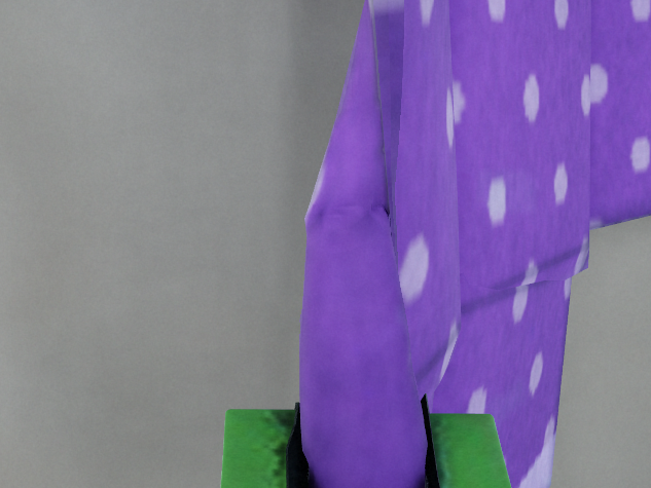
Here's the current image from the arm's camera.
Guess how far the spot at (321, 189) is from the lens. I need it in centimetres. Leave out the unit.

11.3

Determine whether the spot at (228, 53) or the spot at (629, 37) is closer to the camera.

spot at (629, 37)

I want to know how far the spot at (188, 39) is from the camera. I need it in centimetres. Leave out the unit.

30.4

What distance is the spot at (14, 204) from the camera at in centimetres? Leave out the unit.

31.3

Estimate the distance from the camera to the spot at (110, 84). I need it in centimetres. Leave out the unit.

30.6

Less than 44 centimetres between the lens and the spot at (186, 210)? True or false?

true

